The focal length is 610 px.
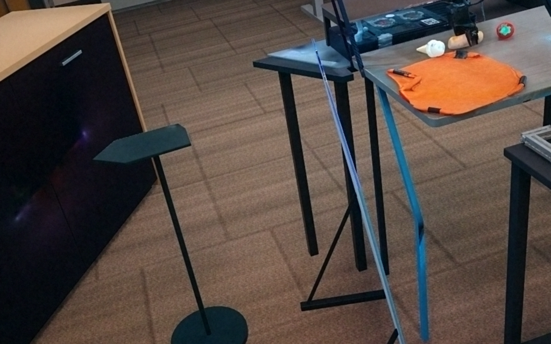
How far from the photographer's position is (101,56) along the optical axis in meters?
2.307

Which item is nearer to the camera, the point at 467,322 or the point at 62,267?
the point at 467,322

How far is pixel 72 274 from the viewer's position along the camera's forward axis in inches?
84.56

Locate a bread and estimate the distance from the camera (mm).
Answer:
(458,43), 1547 mm

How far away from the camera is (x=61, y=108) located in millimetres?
2082

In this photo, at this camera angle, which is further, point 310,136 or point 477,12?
point 310,136

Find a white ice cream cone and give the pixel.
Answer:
(433, 45)

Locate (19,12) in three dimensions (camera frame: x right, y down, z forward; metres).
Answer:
(-1.027, -0.641, 2.450)

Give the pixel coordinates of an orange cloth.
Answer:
(431, 82)

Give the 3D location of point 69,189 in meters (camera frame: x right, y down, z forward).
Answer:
(-0.718, 0.061, 2.127)

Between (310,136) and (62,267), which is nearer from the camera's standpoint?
(62,267)

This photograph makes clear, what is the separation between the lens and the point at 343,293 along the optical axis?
1963 millimetres

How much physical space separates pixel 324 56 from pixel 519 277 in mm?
795

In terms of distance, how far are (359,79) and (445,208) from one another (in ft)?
4.326

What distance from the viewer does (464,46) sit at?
1561 millimetres

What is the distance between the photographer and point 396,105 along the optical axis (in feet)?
10.006

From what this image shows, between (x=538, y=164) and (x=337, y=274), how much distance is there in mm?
1010

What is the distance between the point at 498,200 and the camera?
225.2 centimetres

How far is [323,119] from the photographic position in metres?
3.052

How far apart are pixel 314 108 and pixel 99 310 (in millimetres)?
1570
